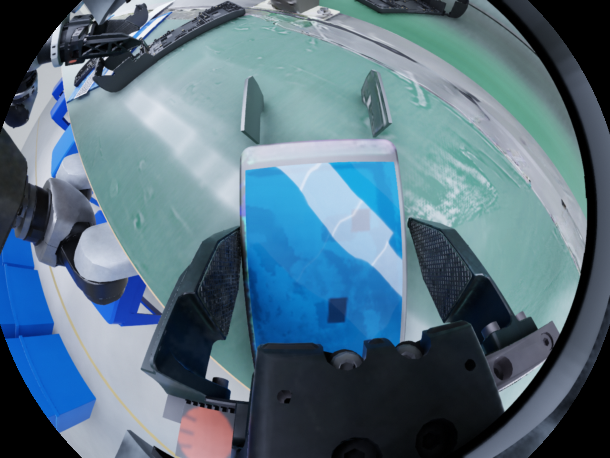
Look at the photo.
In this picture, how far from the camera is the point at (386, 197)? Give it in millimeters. The depth is 93 millimeters.
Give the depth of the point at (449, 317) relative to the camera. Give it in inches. It's roughly 2.7 inches from the lens.
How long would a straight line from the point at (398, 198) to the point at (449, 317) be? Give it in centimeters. roughly 5.7 centimeters
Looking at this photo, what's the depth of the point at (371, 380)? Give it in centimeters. Somewhere near 2.2 centimeters.
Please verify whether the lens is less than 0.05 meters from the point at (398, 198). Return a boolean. False
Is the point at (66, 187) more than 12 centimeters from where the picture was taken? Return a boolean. True
